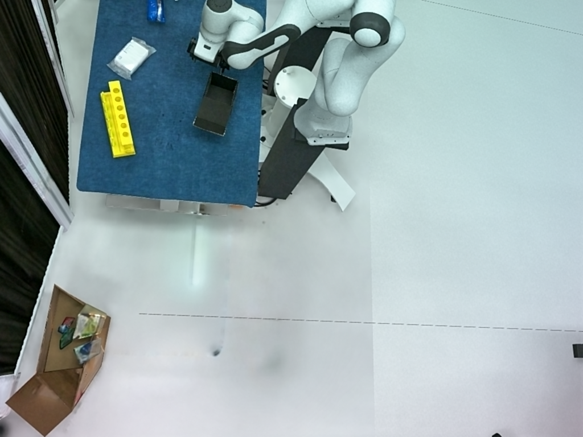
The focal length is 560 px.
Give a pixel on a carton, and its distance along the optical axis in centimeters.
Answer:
(68, 380), 221.0 centimeters

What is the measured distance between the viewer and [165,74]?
6.613ft

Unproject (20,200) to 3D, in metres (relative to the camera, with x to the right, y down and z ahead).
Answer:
(-0.834, -0.055, 1.732)

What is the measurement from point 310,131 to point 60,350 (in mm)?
1329

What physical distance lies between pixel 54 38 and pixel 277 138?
40.43 inches

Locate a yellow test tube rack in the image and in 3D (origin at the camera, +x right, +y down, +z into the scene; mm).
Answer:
(116, 112), at (-571, -346, 1845)

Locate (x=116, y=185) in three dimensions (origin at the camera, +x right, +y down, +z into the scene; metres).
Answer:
(-0.580, -0.111, 1.872)

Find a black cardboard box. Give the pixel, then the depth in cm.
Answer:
(220, 87), 204.8 cm

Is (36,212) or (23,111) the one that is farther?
(36,212)

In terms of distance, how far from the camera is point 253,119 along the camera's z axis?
6.725 ft

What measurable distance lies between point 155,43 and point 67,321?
1.132 m

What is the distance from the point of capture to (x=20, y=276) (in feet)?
6.398

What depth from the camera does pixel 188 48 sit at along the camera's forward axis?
1803 mm

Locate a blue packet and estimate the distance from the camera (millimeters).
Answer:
[153,15], 2033 millimeters

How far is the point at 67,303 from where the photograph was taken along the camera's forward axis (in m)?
2.324

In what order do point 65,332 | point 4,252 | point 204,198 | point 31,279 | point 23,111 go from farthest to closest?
point 65,332
point 31,279
point 204,198
point 4,252
point 23,111

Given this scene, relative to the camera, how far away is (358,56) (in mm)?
1592

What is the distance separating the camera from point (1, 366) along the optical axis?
198.3 centimetres

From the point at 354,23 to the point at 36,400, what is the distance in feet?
5.709

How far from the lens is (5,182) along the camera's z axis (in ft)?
5.117

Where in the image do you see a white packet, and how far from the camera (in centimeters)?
[135, 52], 197.5 centimeters

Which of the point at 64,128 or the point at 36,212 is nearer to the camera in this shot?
the point at 36,212
